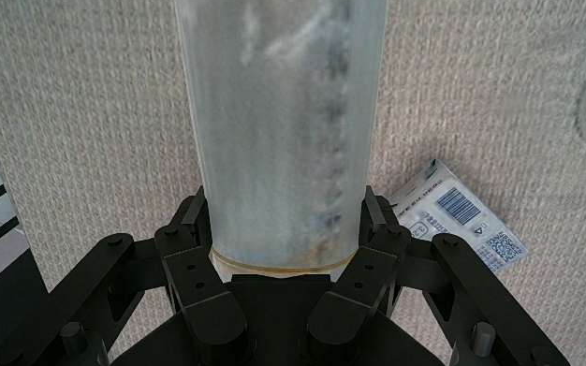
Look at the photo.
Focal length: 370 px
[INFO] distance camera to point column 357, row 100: 0.13 m
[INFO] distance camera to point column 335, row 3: 0.11 m
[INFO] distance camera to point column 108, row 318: 0.12 m
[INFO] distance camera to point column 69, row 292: 0.11 m
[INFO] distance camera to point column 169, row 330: 0.10 m
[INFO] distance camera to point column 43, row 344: 0.09 m
